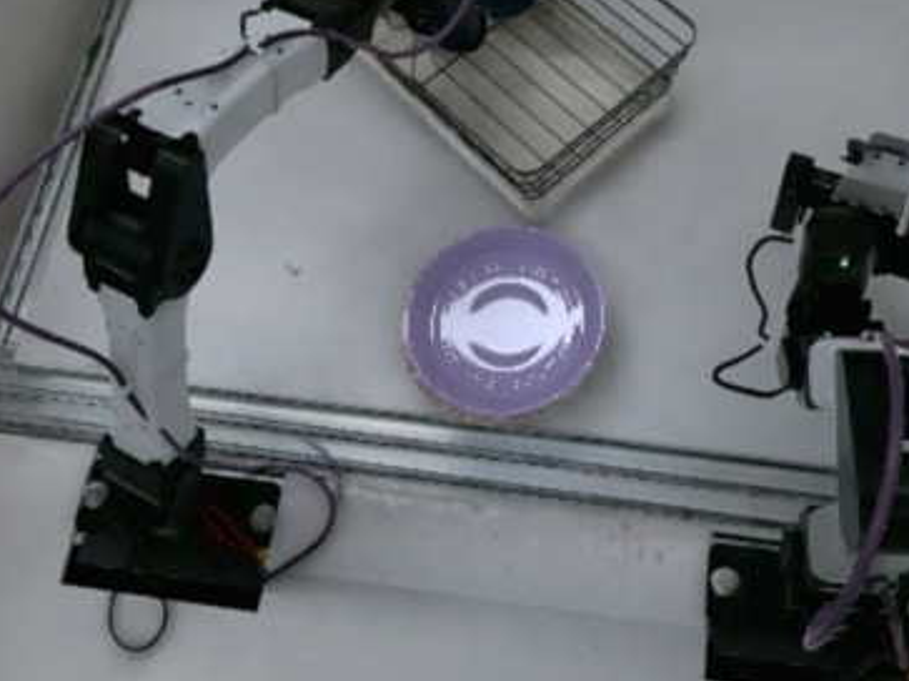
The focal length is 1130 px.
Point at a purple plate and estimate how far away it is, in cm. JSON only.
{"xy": [484, 294], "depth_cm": 116.1}
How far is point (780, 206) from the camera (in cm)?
108.3
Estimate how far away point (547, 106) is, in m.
1.288
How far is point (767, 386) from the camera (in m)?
1.115
